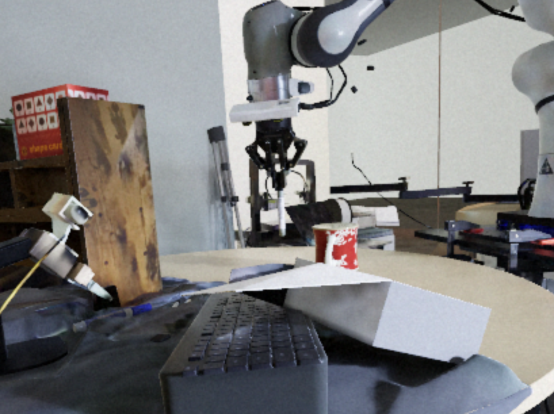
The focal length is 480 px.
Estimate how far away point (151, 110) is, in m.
2.363
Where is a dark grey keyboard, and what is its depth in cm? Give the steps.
Position in the image: (258, 384)
Endpoints: (165, 364), (327, 364)
Apparent size = 327 - 165 = 162 px
Real size ≈ 13.8 cm
Distance from the camera = focal length × real size / apparent size = 480 × 13.8 / 162 = 40.9 cm
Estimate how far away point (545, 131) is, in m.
1.067
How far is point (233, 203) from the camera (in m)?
2.533
